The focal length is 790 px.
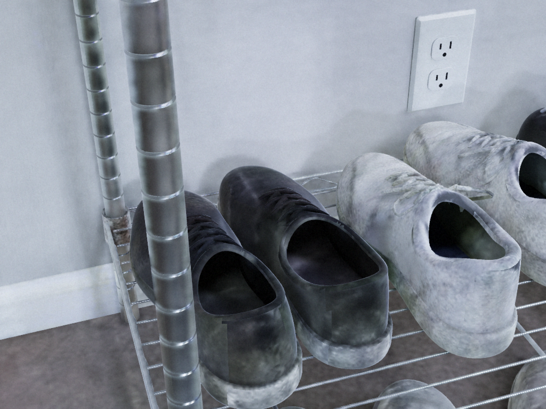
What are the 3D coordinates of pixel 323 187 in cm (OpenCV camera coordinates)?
(6.2, -2.1, 97.0)

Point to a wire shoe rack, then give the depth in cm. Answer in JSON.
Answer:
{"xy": [156, 142], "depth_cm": 37.5}

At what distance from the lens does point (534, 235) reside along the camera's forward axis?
2.444 feet

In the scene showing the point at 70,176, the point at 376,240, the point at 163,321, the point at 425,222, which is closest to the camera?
the point at 163,321

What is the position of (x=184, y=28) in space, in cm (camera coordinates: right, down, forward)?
(-8.9, -17.8, 80.1)

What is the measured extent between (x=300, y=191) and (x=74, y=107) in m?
0.245

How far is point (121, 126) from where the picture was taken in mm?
836

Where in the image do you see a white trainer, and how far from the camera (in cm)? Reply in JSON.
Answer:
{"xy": [458, 263], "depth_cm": 64.6}

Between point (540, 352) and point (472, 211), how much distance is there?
0.136 meters

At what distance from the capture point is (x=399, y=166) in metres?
0.816

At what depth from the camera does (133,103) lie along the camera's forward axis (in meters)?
0.369

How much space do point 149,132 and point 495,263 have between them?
359mm

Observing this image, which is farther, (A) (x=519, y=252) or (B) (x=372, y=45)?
(B) (x=372, y=45)

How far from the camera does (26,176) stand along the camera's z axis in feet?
2.727

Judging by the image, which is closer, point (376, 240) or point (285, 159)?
point (376, 240)

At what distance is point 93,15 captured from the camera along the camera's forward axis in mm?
723

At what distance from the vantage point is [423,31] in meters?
0.889

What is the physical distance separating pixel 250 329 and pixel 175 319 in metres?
0.172

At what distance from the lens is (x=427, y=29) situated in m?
0.890
